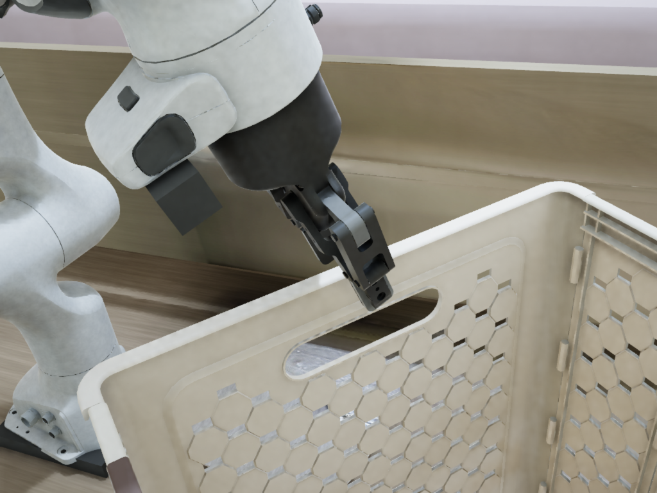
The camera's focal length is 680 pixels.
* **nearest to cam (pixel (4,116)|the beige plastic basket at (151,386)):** the beige plastic basket at (151,386)
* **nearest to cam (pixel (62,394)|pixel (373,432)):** pixel (373,432)
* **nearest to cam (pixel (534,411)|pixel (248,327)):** pixel (248,327)
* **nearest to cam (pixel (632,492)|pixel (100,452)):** pixel (632,492)
